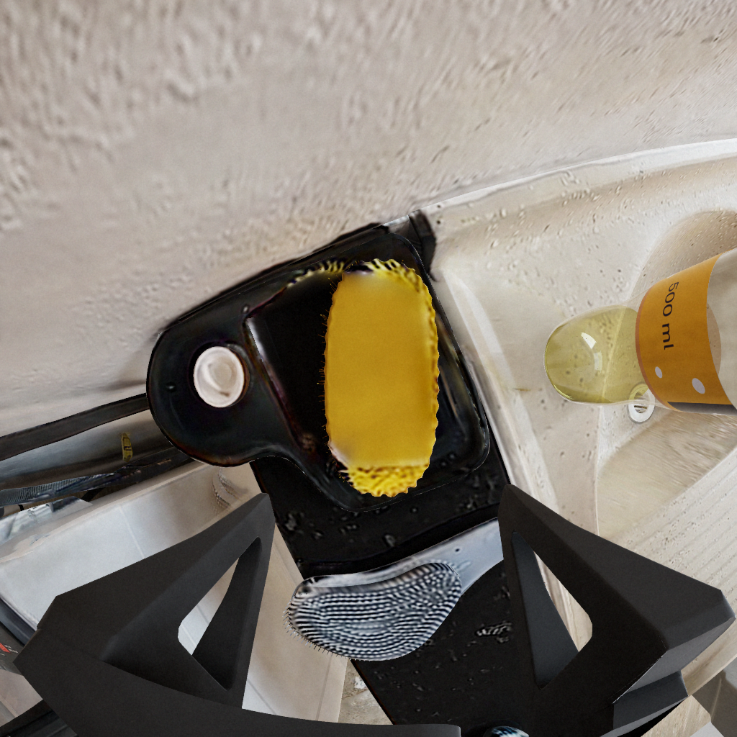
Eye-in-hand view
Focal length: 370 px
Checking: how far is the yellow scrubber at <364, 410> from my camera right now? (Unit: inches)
7.1 inches

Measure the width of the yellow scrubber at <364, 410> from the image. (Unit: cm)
5.5 centimeters

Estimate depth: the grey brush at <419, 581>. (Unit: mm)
191 millimeters

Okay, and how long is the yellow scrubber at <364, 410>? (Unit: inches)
4.8 inches

